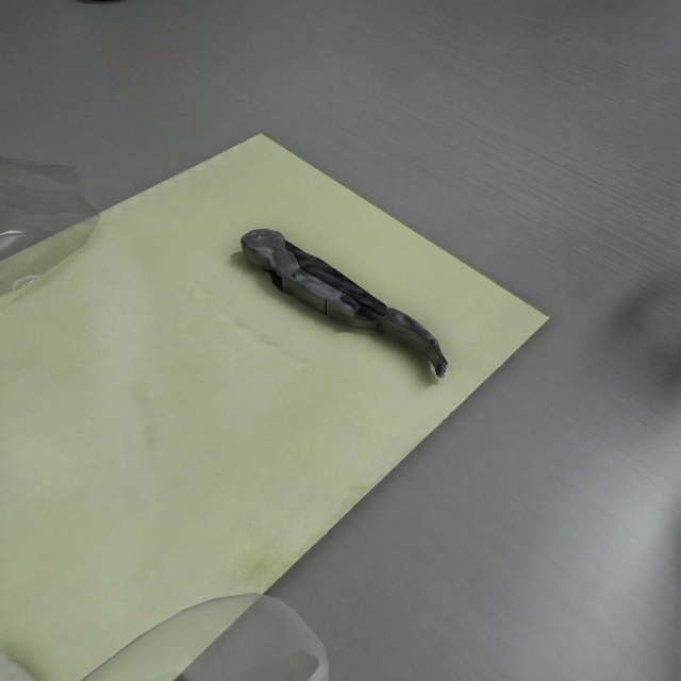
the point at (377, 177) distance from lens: 336 mm
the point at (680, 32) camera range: 467 mm
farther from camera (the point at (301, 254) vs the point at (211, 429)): The point at (301, 254)
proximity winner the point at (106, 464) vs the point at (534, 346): The point at (106, 464)
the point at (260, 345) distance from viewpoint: 254 mm
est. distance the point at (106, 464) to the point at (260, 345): 79 mm
